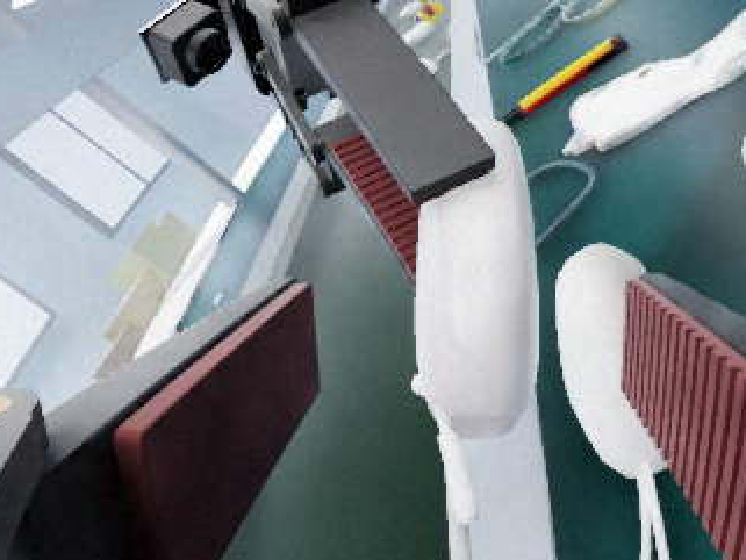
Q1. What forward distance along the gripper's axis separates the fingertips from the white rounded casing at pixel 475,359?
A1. 0.8 inches

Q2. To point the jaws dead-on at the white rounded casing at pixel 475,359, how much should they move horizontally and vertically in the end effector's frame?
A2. right 0.1 inches, down 0.4 inches

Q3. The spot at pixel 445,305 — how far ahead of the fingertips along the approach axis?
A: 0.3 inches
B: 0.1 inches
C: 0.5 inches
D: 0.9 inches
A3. D: 0.9 inches

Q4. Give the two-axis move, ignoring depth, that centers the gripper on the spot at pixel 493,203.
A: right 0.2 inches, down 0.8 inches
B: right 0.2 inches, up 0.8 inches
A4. B: right 0.2 inches, up 0.8 inches

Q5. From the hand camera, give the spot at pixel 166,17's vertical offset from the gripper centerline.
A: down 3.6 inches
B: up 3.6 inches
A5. B: up 3.6 inches

